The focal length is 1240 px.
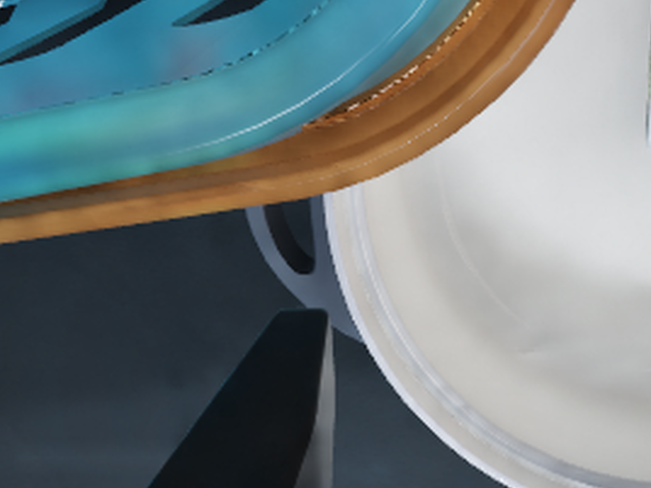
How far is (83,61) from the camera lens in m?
0.172

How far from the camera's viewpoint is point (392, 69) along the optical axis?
0.459 feet

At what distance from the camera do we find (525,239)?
0.255 metres

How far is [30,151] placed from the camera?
142 mm

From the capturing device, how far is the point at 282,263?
22.1cm

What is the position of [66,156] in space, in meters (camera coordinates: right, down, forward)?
(-0.029, -0.010, 0.141)

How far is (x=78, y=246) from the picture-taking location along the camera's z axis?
0.923ft

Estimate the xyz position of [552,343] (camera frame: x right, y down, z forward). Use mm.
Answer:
(47, 21, 257)

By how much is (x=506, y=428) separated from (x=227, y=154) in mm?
100

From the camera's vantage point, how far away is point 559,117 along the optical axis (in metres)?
0.249

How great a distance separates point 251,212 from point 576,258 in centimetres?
7.3

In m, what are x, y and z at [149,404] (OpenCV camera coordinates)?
(-0.039, 0.036, 0.285)

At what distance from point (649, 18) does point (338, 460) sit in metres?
0.117

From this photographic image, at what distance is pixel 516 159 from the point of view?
252 mm

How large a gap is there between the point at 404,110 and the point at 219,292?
0.142 m

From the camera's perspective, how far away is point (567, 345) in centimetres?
25.7
